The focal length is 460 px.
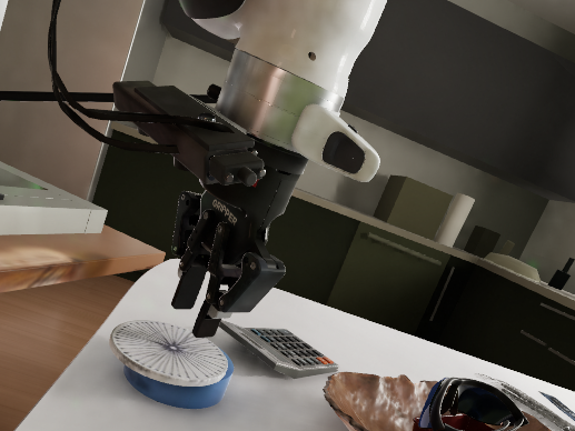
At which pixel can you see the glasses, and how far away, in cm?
(485, 398), 42.0 cm

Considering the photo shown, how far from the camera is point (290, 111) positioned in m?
0.323

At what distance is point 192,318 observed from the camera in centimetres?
56.2

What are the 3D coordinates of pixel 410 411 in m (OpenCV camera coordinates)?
(0.132, 0.211, 0.462)

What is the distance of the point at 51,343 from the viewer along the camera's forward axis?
5.723 feet

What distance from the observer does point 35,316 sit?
6.281 ft

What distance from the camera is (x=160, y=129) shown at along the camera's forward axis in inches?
11.36

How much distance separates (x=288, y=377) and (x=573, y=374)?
183.1 centimetres

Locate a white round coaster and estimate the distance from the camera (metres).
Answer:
[199, 360], 0.378 metres

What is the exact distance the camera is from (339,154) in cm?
33.6

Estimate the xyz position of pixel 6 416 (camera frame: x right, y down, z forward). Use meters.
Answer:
(-0.825, 0.595, 1.265)

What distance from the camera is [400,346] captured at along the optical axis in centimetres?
80.4

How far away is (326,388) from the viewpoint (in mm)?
385

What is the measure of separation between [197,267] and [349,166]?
6.66 inches

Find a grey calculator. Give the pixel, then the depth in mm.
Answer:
[283,353], 514 mm

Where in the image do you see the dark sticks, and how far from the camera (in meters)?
[535,407], 0.706 meters
